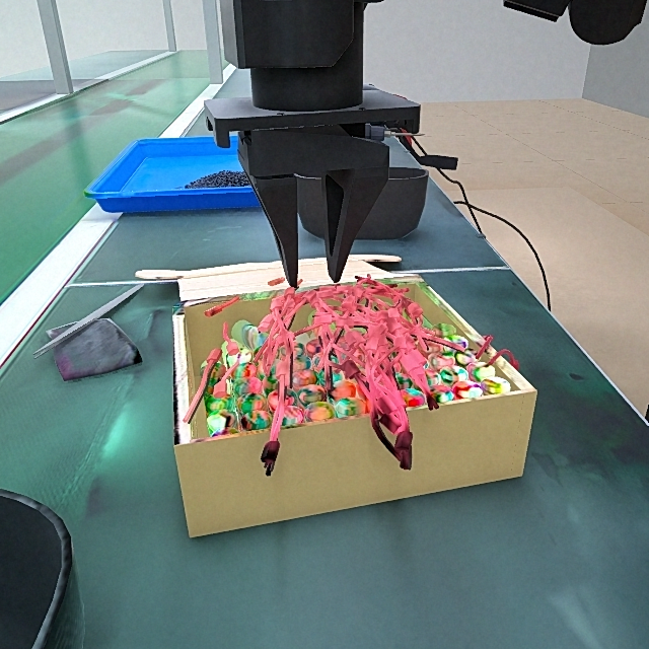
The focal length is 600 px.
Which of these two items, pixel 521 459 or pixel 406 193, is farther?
pixel 406 193

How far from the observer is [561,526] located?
0.274m

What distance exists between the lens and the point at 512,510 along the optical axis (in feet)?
0.929

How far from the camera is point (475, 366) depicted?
0.299 meters

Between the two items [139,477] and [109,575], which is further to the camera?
[139,477]

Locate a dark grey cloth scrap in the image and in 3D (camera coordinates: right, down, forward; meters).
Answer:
[84,352], at (-0.164, 0.019, 0.409)

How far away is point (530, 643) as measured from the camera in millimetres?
224

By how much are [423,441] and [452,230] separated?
402 millimetres

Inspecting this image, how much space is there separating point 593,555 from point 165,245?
48.4cm

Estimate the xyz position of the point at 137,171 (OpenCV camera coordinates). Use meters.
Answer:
(-0.276, -0.225, 0.884)

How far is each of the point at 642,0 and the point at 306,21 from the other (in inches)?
28.12

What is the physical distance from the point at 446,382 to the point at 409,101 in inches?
5.65

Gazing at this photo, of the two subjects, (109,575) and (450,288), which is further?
(450,288)

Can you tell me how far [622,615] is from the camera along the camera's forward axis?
23.4 centimetres

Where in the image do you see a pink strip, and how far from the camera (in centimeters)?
[415,369], 26.7 centimeters

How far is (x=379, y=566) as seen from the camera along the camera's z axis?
256 mm

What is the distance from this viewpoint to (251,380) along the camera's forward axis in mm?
291

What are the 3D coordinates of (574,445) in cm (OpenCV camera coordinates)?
(13.5, 6.6, 32.4)

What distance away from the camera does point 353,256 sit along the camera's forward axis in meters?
0.562
